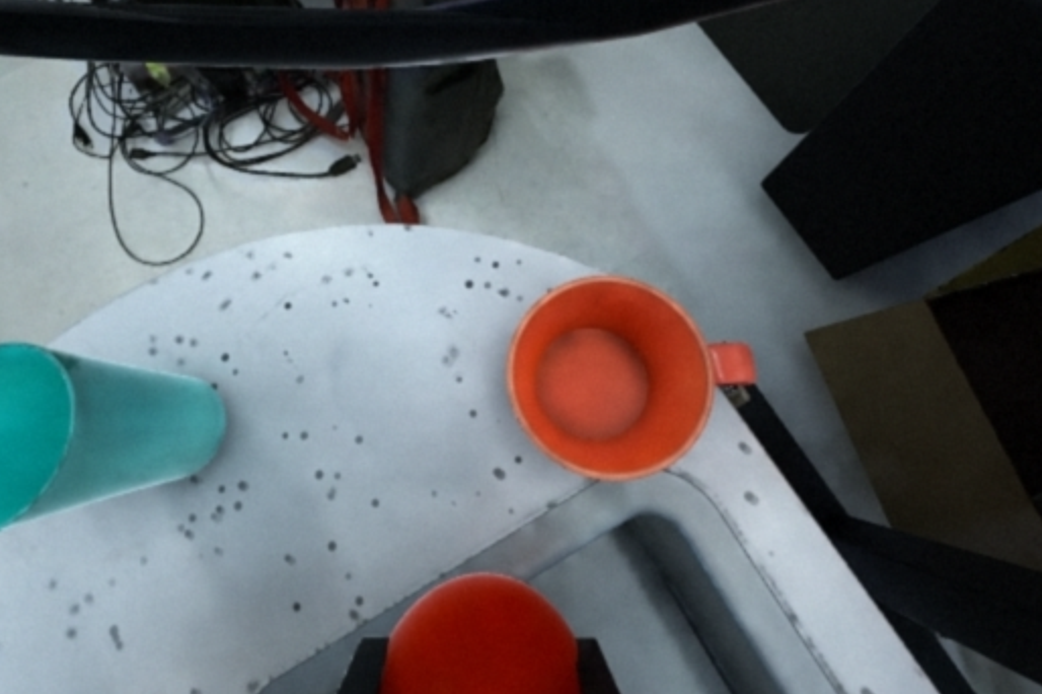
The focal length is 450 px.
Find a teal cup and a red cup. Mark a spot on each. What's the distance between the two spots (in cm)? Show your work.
Teal cup: at (3, 441), depth ~ 13.8 cm
Red cup: at (607, 419), depth ~ 16.2 cm
Gap in the image plane ~ 19.0 cm
Depth gap = 16.2 - 13.8 = 2.4 cm
Total distance = sqrt(gap in the image plane**2 + depth gap**2) = sqrt(19.0**2 + 2.4**2) = 19.2 cm
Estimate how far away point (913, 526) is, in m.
0.578
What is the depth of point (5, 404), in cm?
13.8
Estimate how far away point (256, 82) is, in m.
0.908
